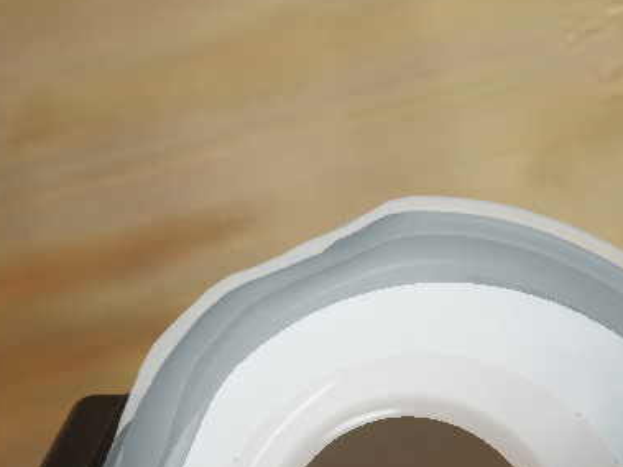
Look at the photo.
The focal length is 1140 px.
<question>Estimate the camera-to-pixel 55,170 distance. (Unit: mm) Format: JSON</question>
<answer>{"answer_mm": 181}</answer>
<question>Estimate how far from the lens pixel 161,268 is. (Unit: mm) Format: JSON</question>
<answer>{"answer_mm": 178}</answer>
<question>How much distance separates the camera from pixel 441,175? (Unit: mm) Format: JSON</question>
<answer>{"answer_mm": 181}</answer>
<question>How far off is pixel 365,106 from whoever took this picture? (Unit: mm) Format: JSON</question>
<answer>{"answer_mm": 184}</answer>
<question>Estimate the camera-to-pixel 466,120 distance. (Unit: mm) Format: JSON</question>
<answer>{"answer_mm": 183}</answer>
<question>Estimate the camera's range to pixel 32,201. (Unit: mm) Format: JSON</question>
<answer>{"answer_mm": 180}</answer>
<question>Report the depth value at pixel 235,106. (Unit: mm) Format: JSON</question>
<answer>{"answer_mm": 183}</answer>
